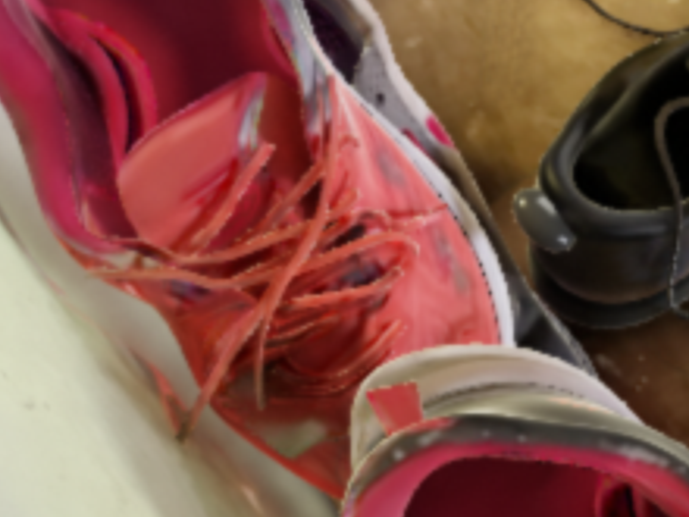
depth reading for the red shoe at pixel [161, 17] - 367 millimetres
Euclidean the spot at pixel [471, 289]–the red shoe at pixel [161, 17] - 150 millimetres
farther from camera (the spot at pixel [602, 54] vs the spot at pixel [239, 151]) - the spot at pixel [602, 54]
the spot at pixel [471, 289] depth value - 391 millimetres
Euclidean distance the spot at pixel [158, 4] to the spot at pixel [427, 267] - 132 millimetres
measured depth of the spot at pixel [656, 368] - 461 millimetres
